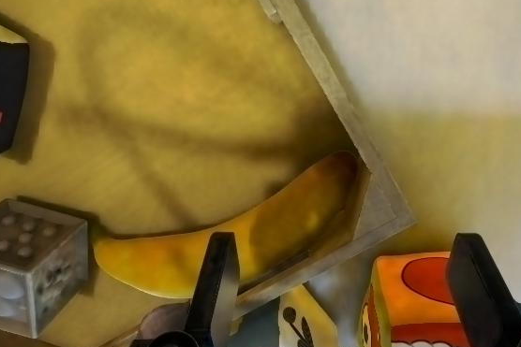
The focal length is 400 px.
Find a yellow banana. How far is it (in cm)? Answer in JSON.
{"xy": [273, 243], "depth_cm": 23.2}
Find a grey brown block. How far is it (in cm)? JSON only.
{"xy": [7, 247], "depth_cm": 22.3}
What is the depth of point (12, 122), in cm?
23.5
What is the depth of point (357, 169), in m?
0.242
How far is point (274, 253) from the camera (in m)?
0.234
